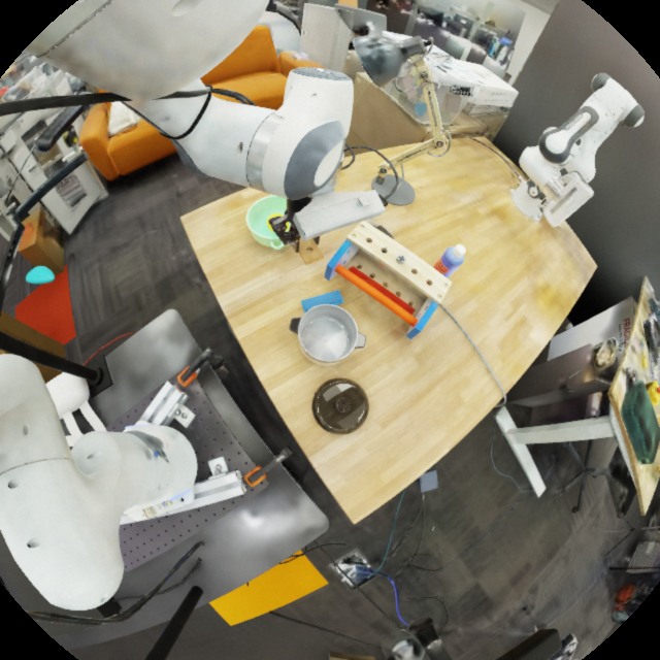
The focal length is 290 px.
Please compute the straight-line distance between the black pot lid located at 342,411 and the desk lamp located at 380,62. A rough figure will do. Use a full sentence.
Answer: In the real scene, the black pot lid located at 342,411 and the desk lamp located at 380,62 are separated by 31 inches, point to point.
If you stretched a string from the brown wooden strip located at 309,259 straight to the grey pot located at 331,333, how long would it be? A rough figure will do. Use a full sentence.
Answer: A string stretched from the brown wooden strip located at 309,259 to the grey pot located at 331,333 would measure 7 inches.
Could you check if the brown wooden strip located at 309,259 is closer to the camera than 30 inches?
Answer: yes
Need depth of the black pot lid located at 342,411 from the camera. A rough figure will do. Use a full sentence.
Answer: Along the camera's viewing axis, the black pot lid located at 342,411 is 22 inches out.
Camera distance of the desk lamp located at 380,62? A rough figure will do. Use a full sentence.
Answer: The camera depth at the desk lamp located at 380,62 is 17 inches.
